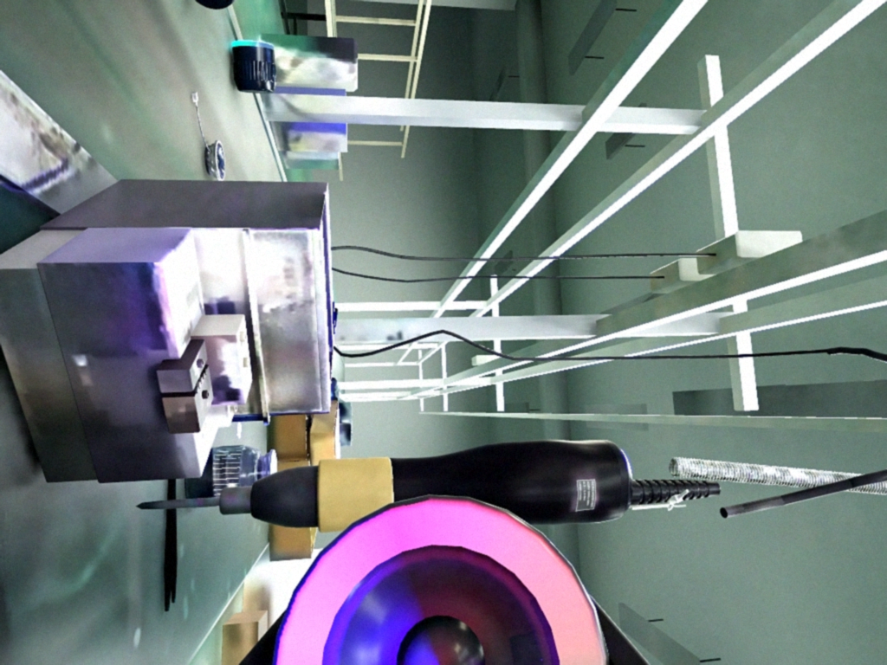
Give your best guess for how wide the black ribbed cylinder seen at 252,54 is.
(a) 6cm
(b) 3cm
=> (a) 6cm
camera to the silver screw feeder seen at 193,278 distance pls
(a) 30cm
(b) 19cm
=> (a) 30cm
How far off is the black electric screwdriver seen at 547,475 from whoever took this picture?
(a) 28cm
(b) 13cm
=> (a) 28cm
